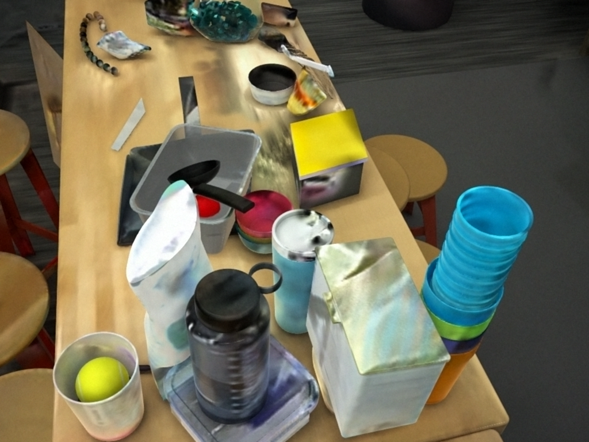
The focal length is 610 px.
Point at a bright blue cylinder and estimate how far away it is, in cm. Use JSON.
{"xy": [475, 269], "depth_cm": 62.2}
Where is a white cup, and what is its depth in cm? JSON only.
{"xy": [119, 422], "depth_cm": 75.3}
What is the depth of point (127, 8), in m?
1.632
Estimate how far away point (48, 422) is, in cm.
112.4
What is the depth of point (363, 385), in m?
0.646
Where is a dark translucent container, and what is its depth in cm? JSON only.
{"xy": [234, 398], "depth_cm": 68.9}
